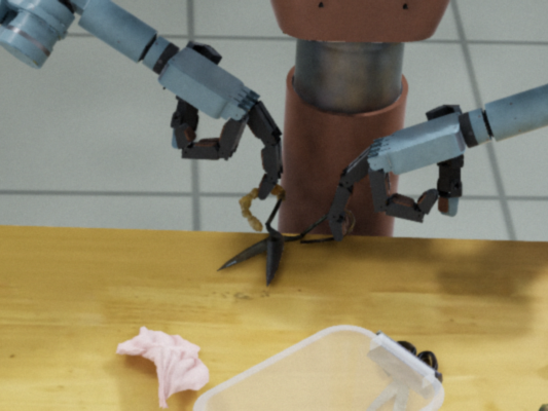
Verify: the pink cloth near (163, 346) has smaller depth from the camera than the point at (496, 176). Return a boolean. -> true
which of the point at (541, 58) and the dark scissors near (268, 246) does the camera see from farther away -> The point at (541, 58) is deeper.
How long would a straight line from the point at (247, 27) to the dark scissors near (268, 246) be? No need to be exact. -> Looks like 2.0 m.
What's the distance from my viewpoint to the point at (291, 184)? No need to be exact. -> Somewhere near 2.5 m.
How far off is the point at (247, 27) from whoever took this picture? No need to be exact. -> Around 4.3 m.
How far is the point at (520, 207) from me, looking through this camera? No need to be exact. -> I'd estimate 3.8 m.
